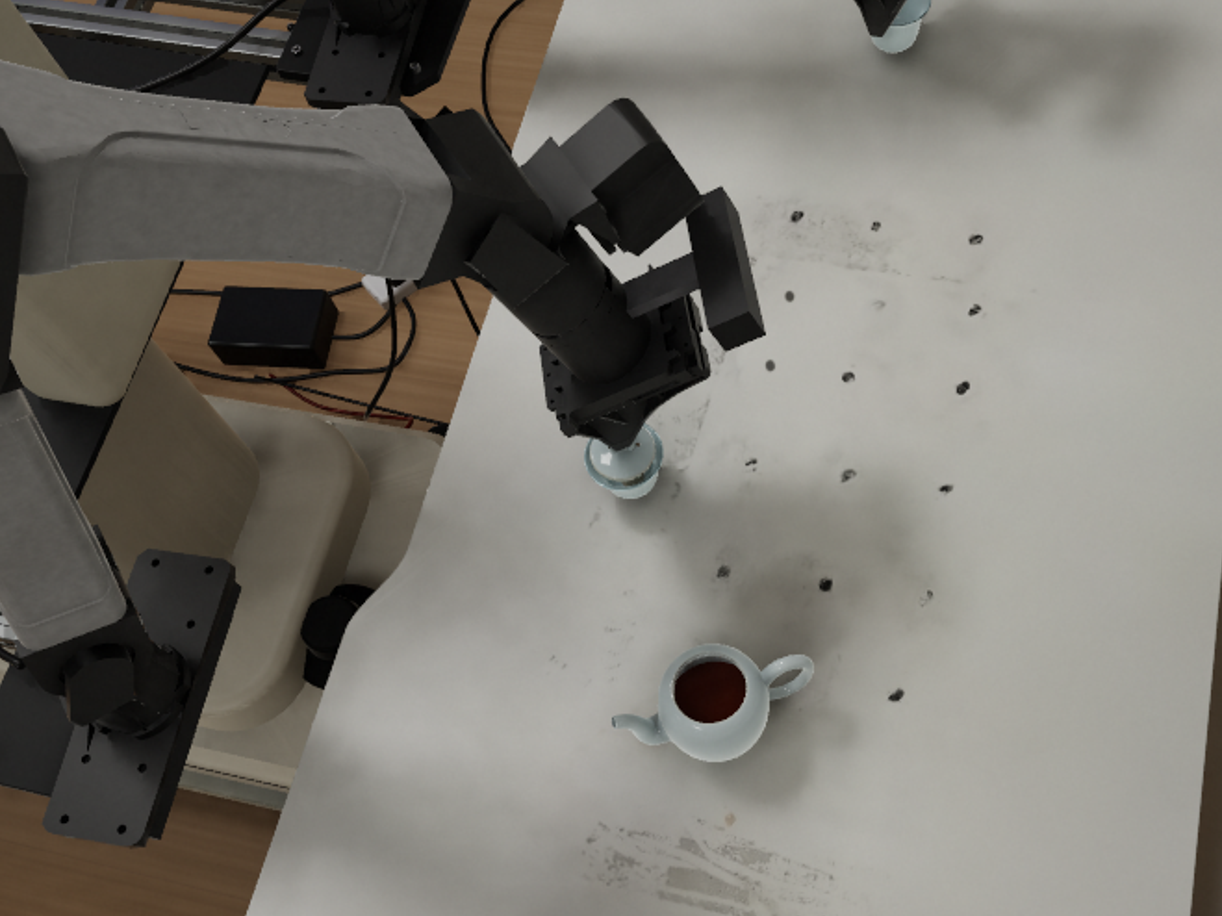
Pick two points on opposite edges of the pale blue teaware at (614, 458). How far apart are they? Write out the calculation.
Physical size ≈ 4.4 cm
Edge pixels: (593, 465), (654, 448)
Apparent size = √((654 − 593)² + (465 − 448)²) = 63 px
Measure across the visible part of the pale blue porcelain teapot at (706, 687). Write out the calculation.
Physical size ≈ 7.3 cm
Edge pixels: (678, 656), (756, 741)
Apparent size = √((756 − 678)² + (741 − 656)²) = 115 px
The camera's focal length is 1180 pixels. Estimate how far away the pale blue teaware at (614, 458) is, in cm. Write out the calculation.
Depth = focal length × physical size ÷ apparent size = 1180 × 4.4 ÷ 63 = 82.4 cm
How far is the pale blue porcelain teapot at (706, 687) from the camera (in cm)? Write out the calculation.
Depth = focal length × physical size ÷ apparent size = 1180 × 7.3 ÷ 115 = 74.9 cm
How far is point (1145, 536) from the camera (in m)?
0.821
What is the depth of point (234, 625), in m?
1.409
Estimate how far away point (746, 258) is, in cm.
67.6
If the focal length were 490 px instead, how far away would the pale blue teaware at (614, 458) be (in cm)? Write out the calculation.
Depth = focal length × physical size ÷ apparent size = 490 × 4.4 ÷ 63 = 34.2 cm
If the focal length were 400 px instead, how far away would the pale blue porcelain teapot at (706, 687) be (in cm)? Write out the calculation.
Depth = focal length × physical size ÷ apparent size = 400 × 7.3 ÷ 115 = 25.4 cm
